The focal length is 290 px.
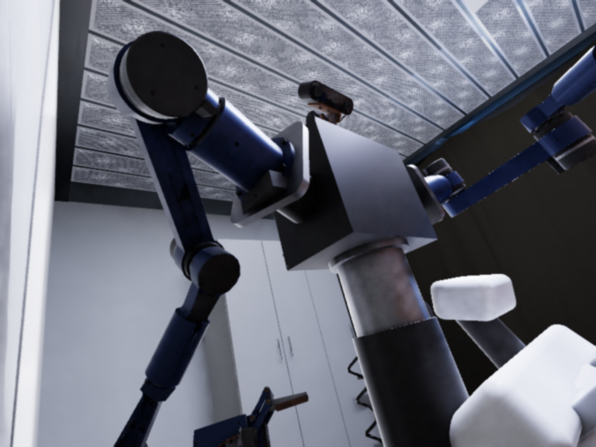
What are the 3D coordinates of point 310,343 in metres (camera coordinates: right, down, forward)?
(0.102, 0.959, 2.325)

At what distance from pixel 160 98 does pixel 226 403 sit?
215.6cm

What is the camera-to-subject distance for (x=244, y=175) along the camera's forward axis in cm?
44.2

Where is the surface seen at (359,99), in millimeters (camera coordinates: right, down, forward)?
(424, -851, 2000)

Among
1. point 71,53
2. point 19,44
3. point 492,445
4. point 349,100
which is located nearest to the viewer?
point 19,44

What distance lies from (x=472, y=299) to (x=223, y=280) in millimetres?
469

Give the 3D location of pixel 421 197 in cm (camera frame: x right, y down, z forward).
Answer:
(31.3, -6.6, 73.6)

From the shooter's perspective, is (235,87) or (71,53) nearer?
(71,53)

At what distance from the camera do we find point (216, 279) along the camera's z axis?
0.469 m

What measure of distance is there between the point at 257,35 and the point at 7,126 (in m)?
1.405

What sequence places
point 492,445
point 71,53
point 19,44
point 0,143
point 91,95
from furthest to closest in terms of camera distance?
point 91,95
point 71,53
point 492,445
point 19,44
point 0,143

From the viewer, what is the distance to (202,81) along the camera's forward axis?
0.335 meters

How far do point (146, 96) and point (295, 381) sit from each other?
2.204 m

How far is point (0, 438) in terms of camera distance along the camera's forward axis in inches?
14.26

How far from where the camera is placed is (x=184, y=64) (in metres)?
0.320

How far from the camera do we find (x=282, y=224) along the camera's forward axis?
1.962 ft

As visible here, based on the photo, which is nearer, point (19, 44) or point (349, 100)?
point (19, 44)

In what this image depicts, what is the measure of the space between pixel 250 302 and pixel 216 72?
1527 mm

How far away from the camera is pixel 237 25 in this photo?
1371 mm

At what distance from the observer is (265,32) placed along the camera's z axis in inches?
56.39

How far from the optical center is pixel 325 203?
1.657ft

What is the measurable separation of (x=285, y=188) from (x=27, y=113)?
0.427 metres
